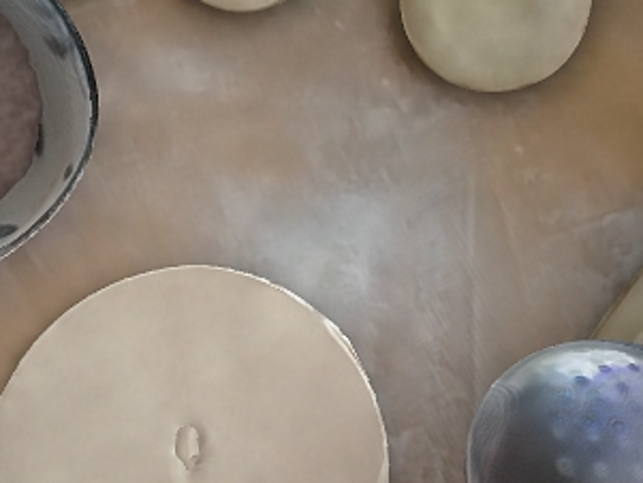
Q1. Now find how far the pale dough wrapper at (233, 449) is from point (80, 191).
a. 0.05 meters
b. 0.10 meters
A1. b.

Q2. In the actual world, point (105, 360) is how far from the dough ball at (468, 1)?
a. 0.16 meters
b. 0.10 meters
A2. a.

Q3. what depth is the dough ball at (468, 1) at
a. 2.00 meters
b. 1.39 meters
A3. b.

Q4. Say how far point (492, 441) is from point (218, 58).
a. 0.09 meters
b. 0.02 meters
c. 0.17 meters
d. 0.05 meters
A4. c.

